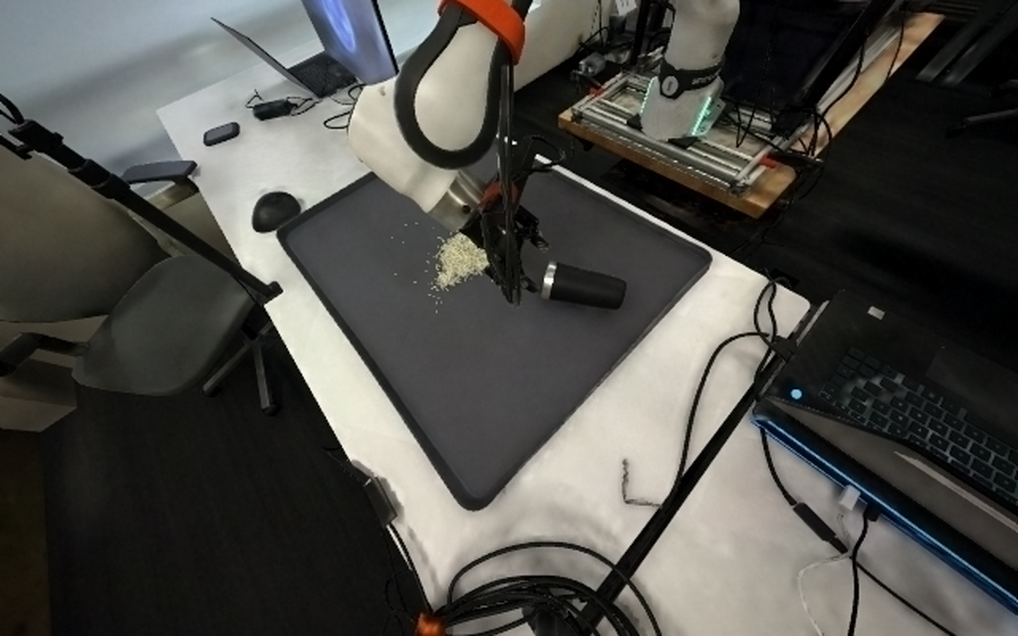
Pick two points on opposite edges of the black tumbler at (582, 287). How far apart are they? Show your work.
True span ≈ 14.3 cm
Endpoints: (544, 278), (624, 298)
Span in pixels = √((624 - 544)² + (298 - 278)²) = 82 px
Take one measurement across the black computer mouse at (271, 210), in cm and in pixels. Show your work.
True span ≈ 12.8 cm
Endpoints: (251, 225), (294, 195)
Span in pixels = √((294 - 251)² + (225 - 195)²) = 52 px
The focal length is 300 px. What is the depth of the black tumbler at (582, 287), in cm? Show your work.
Depth = focal length · true span / span in pixels = 300 · 14.3 / 82 = 52.3 cm
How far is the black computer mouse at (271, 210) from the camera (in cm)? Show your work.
Depth = focal length · true span / span in pixels = 300 · 12.8 / 52 = 73.8 cm
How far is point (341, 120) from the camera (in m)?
1.013
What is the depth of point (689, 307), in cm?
54.8
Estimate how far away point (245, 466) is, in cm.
123.0
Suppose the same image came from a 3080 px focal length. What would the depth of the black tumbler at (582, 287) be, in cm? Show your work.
Depth = focal length · true span / span in pixels = 3080 · 14.3 / 82 = 537.1 cm
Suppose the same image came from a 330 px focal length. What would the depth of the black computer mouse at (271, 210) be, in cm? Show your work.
Depth = focal length · true span / span in pixels = 330 · 12.8 / 52 = 81.2 cm
